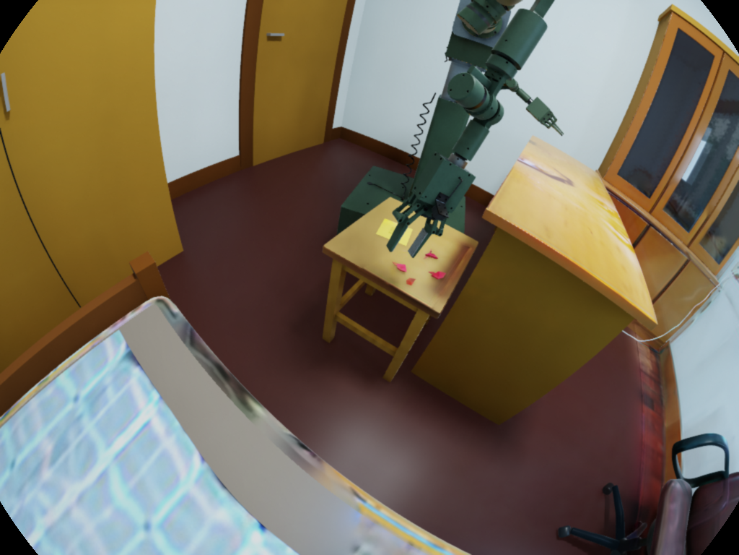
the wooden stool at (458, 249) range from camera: 93.8cm
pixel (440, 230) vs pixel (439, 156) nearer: Pixel (439, 156)
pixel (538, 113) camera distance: 117.9cm
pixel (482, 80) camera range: 40.2cm
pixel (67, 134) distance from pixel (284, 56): 159.2cm
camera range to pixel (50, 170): 54.9cm
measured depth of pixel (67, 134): 54.8cm
